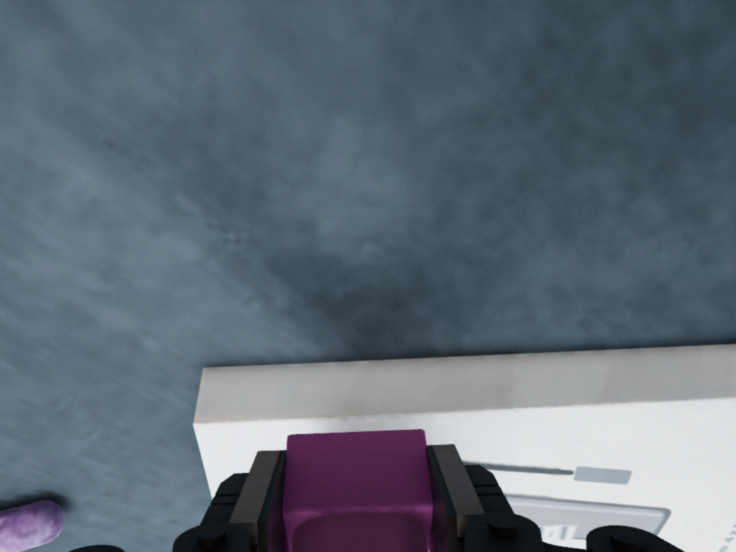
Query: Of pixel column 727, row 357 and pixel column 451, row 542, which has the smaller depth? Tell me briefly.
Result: It looks like pixel column 451, row 542 is nearer.
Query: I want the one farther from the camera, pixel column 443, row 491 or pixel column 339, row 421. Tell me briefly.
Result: It would be pixel column 339, row 421.
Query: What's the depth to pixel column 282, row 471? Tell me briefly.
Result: 5.5 in.
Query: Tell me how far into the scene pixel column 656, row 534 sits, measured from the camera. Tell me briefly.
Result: 9.4 in, roughly.
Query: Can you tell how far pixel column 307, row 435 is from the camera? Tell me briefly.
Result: Approximately 5.9 in.
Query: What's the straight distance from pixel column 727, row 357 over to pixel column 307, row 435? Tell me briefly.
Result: Straight line: 5.4 in.
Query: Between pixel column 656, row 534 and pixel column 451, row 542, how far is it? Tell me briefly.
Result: I get 6.2 in.
